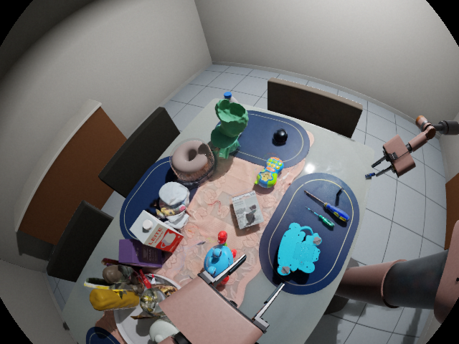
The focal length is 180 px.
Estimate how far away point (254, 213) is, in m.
0.577
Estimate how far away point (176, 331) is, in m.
0.336
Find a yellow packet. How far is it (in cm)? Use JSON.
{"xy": [107, 303], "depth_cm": 34.4}
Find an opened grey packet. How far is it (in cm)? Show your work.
Position in the image: (249, 205)
Edge pixels: (235, 213), (259, 205)
Span in pixels = √((259 - 235)² + (213 - 205)²) = 25 px
Physical span ≈ 8.6 cm
Distance from the camera = focal length · physical span / span in pixels = 180 · 8.6 / 25 = 61.9 cm
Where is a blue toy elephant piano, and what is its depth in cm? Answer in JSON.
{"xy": [287, 236], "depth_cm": 51.3}
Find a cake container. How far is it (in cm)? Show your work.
Position in the image: (195, 155)
Edge pixels: (172, 169), (210, 150)
Span in pixels = √((210 - 172)² + (169 - 150)²) = 42 px
Physical span ≈ 16.4 cm
Distance from the camera = focal length · physical span / span in pixels = 180 · 16.4 / 42 = 70.3 cm
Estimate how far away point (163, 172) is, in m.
0.779
